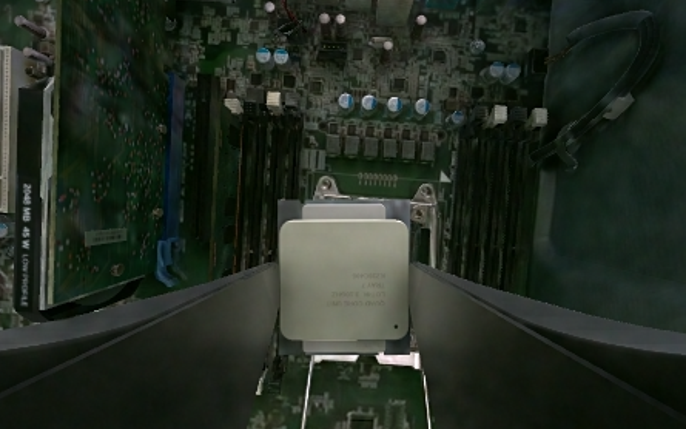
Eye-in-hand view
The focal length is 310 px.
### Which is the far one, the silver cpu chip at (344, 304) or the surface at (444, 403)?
The silver cpu chip at (344, 304)

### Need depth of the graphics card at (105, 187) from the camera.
Roughly 126 millimetres

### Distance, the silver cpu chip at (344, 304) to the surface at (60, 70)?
Roughly 121 millimetres

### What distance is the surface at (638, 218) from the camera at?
Roughly 112 millimetres

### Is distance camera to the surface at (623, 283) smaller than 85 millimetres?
Nope

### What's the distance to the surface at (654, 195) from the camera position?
Roughly 107 millimetres

